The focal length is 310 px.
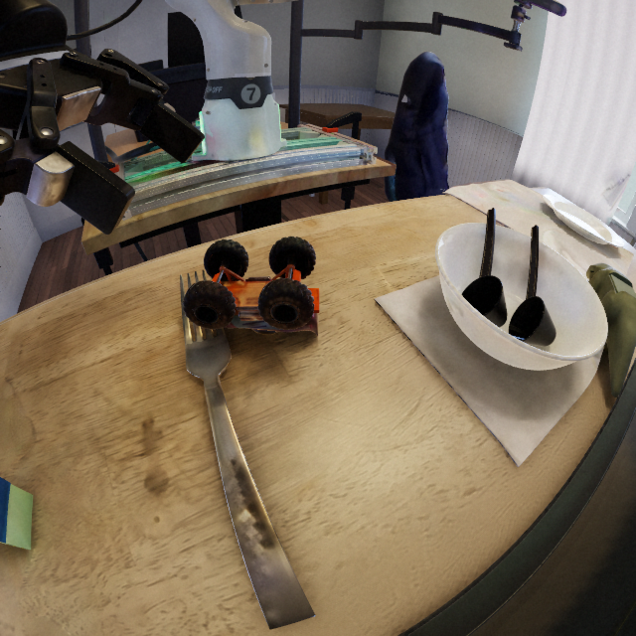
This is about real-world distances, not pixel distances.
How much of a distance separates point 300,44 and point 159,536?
3.343 ft

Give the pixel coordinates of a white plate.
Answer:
[601,236]

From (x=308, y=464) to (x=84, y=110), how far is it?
210 mm

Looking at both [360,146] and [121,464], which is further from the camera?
[360,146]

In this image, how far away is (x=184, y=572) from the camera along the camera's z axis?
9.1cm

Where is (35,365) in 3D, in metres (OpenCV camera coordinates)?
(-0.200, 0.033, 0.154)

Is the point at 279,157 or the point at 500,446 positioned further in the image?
the point at 279,157

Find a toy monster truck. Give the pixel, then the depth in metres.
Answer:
(237, 307), 0.164 metres

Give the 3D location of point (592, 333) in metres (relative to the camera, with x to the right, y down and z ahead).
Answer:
(0.185, 0.010, 0.151)

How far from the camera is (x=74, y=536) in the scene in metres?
0.089

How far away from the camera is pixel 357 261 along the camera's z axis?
249 millimetres

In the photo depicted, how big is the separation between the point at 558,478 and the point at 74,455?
0.268 m

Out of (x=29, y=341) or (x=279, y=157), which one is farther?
(x=279, y=157)

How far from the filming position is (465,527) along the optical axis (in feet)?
0.361

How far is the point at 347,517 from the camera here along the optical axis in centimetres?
11.6

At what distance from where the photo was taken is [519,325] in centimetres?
19.4

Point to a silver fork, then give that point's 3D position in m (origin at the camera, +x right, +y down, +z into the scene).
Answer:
(248, 512), at (-0.029, 0.081, 0.110)

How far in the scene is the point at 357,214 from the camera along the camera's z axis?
312 mm

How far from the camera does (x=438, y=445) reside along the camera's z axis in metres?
0.141

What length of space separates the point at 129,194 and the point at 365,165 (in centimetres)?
58.3
